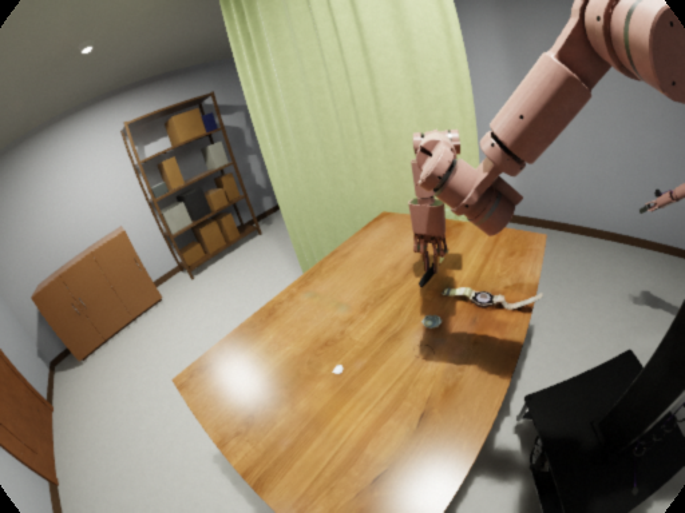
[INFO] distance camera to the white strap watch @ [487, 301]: 0.620 metres.
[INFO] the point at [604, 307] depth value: 1.210 metres.
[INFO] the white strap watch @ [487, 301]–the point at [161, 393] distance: 1.963 metres.
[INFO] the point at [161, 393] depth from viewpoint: 1.479 metres.
